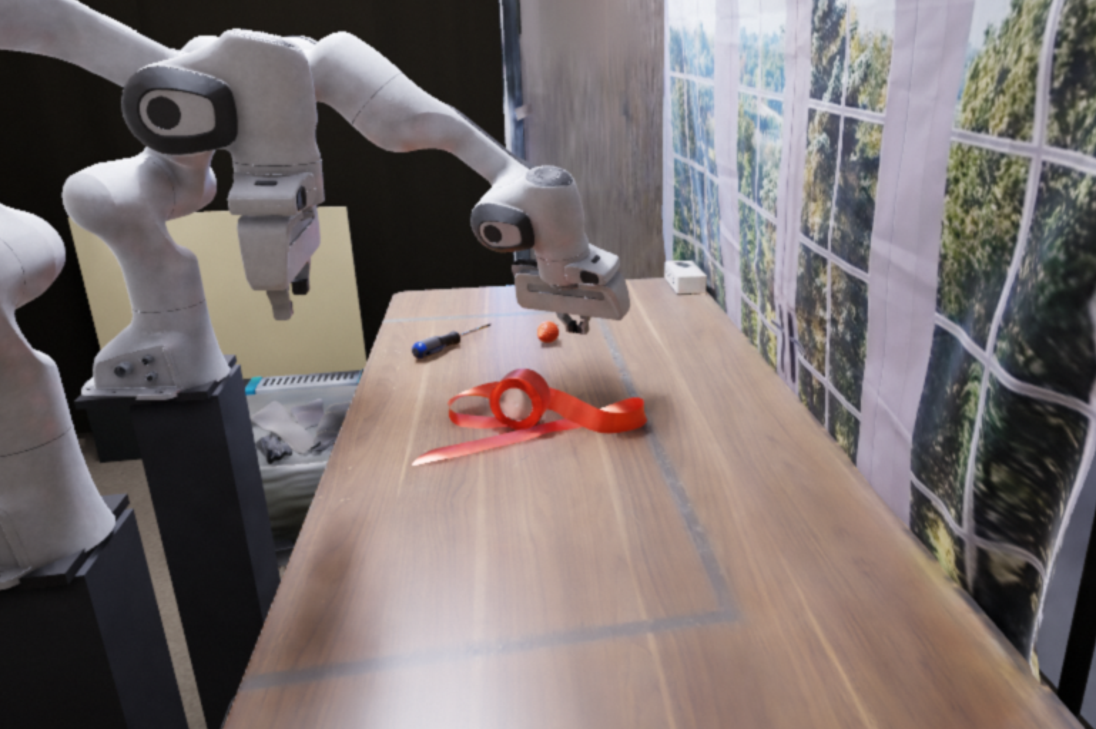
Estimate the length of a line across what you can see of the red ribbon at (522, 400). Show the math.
Physical span ≈ 10.8 cm
Edge pixels: (517, 369), (528, 438)
Apparent span = √((528 − 517)² + (438 − 369)²) = 70 px
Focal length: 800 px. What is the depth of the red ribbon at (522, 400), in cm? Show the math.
Depth = focal length × physical span / apparent span = 800 × 10.8 / 70 = 123.4 cm
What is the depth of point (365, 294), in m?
3.109
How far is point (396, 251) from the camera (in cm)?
305.3
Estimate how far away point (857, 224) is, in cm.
104.7
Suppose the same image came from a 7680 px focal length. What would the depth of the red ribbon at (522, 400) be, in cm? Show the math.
Depth = focal length × physical span / apparent span = 7680 × 10.8 / 70 = 1184.9 cm
